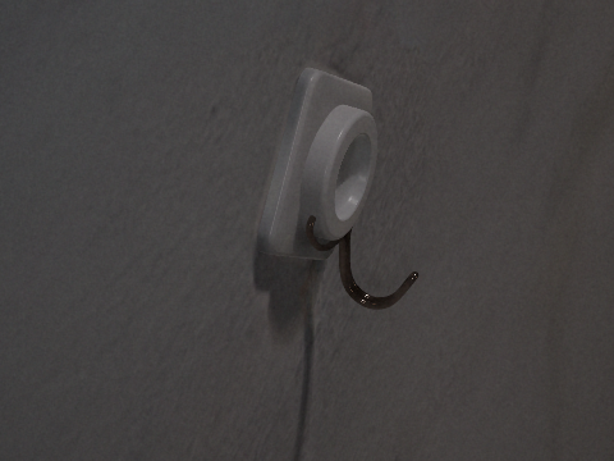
depth from camera for the point at <402, 375>
Answer:
Around 57 cm.
depth from camera for the point at <581, 59>
Answer:
Around 65 cm.
depth from camera for the point at <594, 80>
Answer:
Around 67 cm.
depth from camera for the wall hook at <324, 123>
Answer:
Around 45 cm.
depth from camera for the point at <426, 150>
Answer:
Around 53 cm.
depth from camera for the point at <317, 103>
Answer:
Around 45 cm.
The point at <594, 80> and the wall hook at <324, 123>: distance?
Answer:
Around 24 cm.
Roughly how far is the point at <609, 436> from the point at <402, 375> in the actual scene?
Answer:
Around 30 cm.
